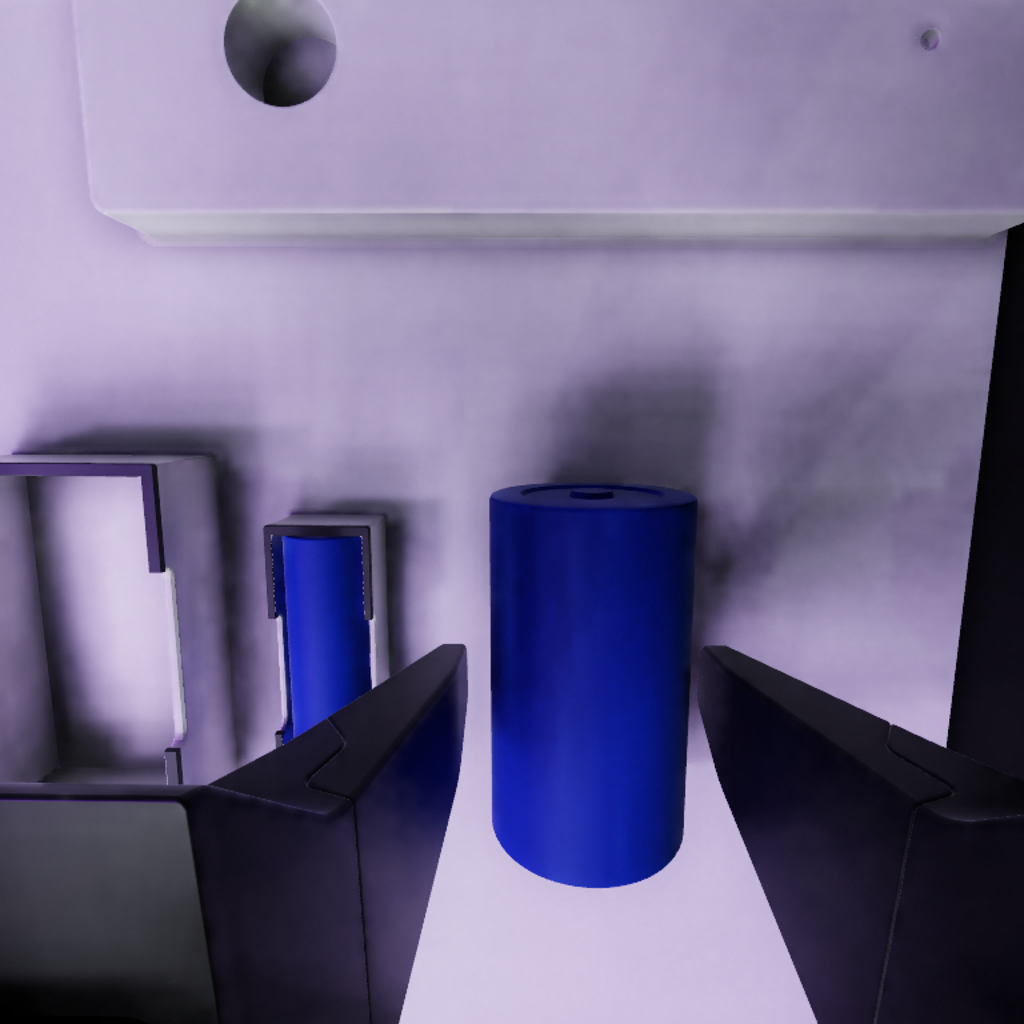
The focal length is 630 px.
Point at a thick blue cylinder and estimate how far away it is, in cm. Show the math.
Pixel: (590, 812)
Endpoints: (594, 482), (594, 887)
Span in the image = 887 - 482 = 405 px
Real span ≈ 6.0 cm
Depth = focal length · real span / span in the image = 630 · 6.0 / 405 = 9.3 cm
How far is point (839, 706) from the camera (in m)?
0.077
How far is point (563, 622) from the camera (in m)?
0.088
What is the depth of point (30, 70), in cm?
10.8
